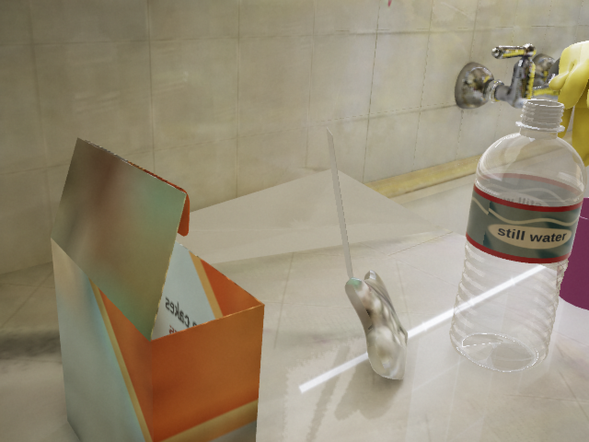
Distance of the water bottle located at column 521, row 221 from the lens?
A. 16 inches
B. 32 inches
A
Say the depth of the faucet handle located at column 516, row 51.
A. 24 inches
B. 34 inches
B
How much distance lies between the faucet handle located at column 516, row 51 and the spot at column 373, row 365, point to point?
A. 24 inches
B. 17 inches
A
